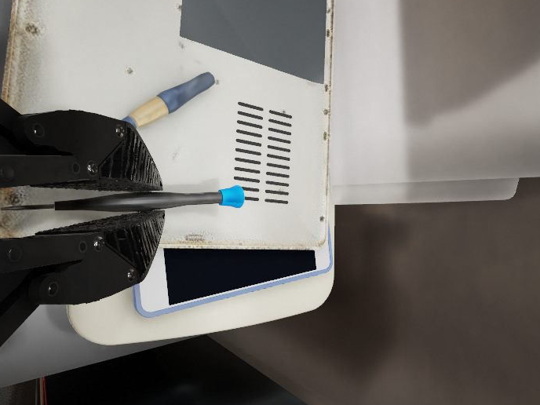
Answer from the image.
Straight-line distance, the blue capped black screwdriver @ (103, 202) to pixel (476, 38): 27.2 centimetres.
The image puts pixel (252, 182) at a depth of 26.2 centimetres.
In this image, the depth of the blue capped black screwdriver @ (103, 202) is roughly 17.7 centimetres.
Relative to the camera, pixel (476, 38) sits at a depth of 24.8 centimetres.
The camera depth at pixel (527, 125) is 22.9 centimetres.
Pixel (92, 31) is at a depth of 21.0 centimetres.
Relative to the camera, pixel (464, 167) sits at a depth of 25.0 centimetres.
Pixel (308, 226) and pixel (252, 182) sit about 6.2 centimetres from each other.
